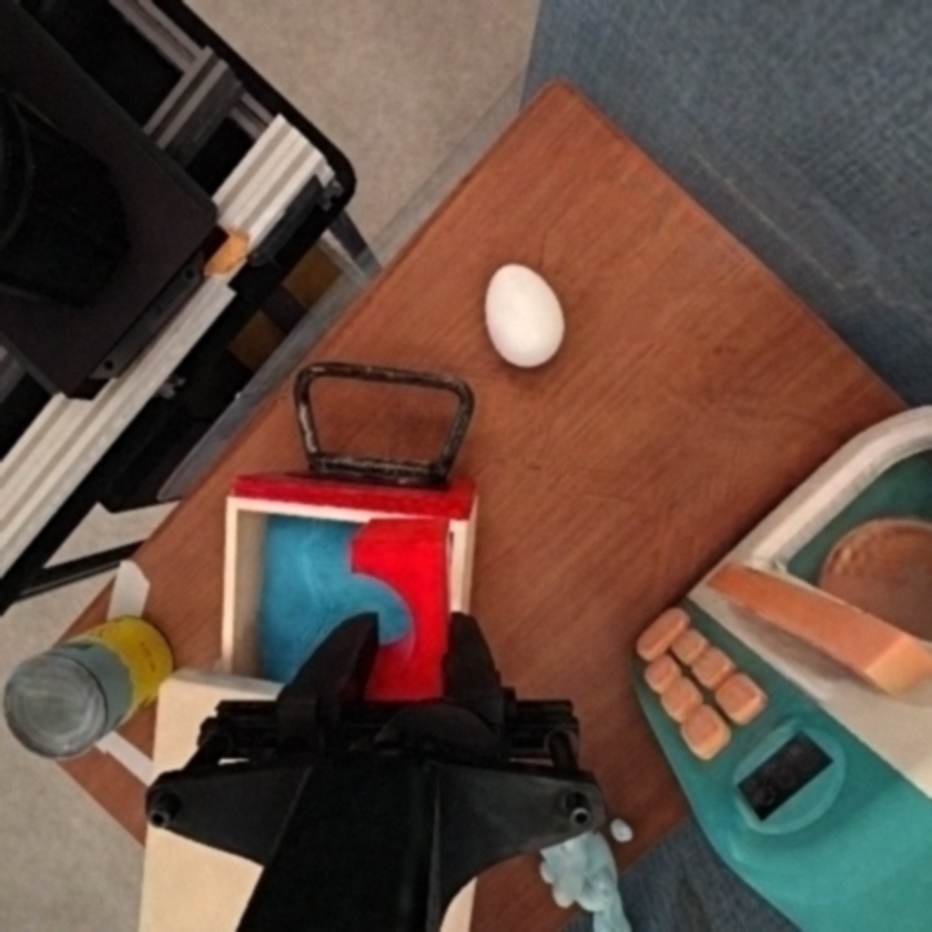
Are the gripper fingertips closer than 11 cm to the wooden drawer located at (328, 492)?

yes

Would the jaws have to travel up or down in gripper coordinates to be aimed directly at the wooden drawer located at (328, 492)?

up

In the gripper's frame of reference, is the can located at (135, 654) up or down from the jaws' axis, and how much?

down: 7.0 cm

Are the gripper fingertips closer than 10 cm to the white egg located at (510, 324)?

no

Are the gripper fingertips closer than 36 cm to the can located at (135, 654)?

yes

